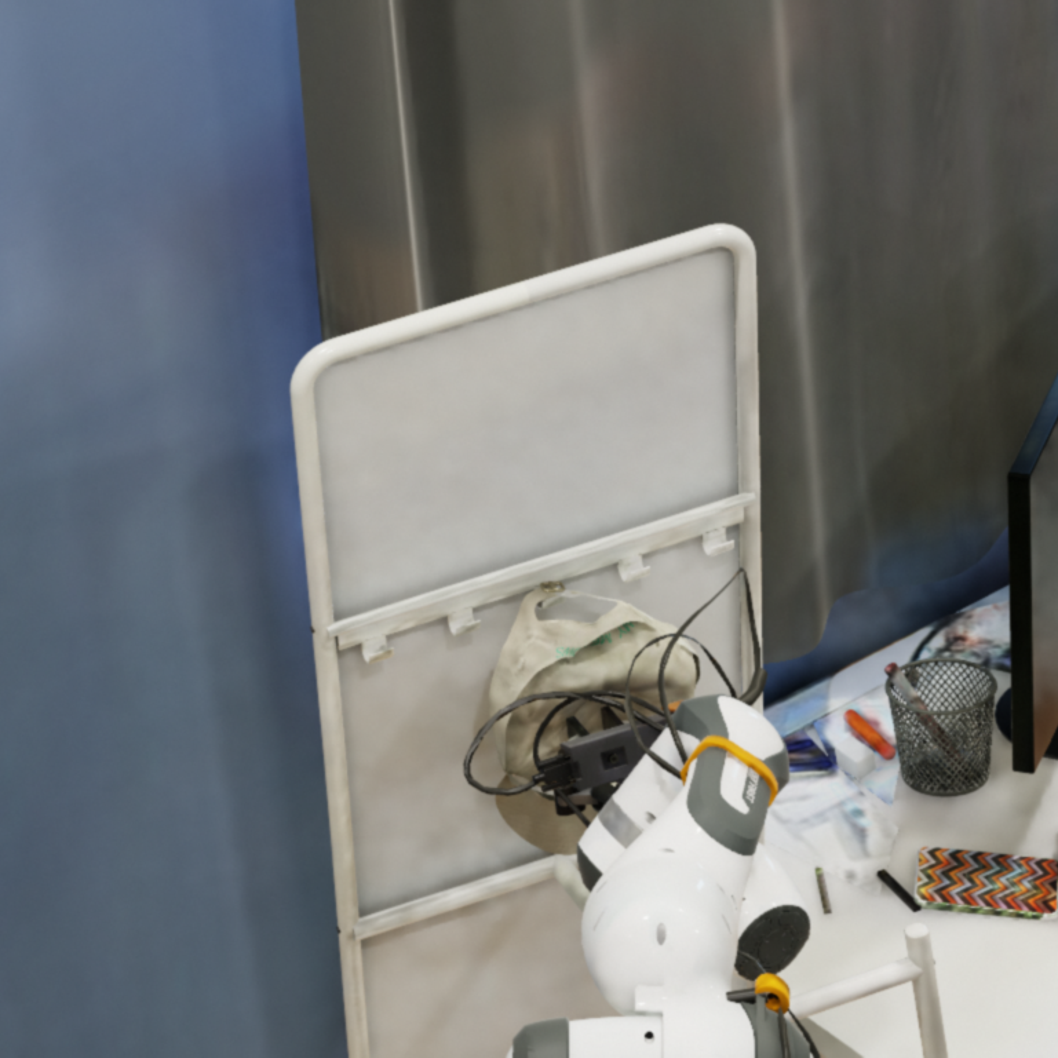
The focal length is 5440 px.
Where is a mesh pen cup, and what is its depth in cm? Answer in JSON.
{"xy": [930, 768], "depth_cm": 500.4}
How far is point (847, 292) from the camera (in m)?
4.893
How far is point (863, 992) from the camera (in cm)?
437.6
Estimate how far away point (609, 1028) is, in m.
3.700
